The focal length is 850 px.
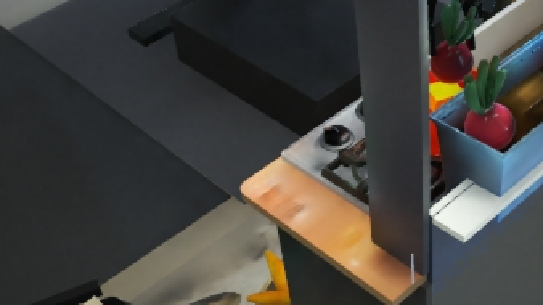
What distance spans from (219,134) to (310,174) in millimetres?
1010

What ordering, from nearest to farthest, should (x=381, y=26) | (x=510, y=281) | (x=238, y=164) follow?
(x=381, y=26)
(x=510, y=281)
(x=238, y=164)

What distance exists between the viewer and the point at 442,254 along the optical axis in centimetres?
96.3

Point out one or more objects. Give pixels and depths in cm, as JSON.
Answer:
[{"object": "radish", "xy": [445, 63], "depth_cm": 102.1}]

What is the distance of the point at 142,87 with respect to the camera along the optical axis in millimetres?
2287

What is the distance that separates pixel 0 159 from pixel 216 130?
0.54m

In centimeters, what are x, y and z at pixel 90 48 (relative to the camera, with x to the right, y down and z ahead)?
(-51.6, -29.6, 245.9)

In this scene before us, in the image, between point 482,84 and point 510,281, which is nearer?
point 482,84

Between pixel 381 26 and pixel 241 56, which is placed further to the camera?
pixel 241 56

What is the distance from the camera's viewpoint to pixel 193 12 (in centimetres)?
226.4

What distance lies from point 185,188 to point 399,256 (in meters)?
1.04

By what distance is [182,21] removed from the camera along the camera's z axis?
2.23m

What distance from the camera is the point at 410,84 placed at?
795 mm

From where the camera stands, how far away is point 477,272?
1.05 meters

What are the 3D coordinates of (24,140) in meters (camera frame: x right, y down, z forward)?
(-0.622, -0.030, 2.171)

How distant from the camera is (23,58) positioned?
2.46 metres

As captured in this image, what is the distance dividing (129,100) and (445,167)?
4.646ft

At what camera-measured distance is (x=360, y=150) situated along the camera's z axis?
1.10 m
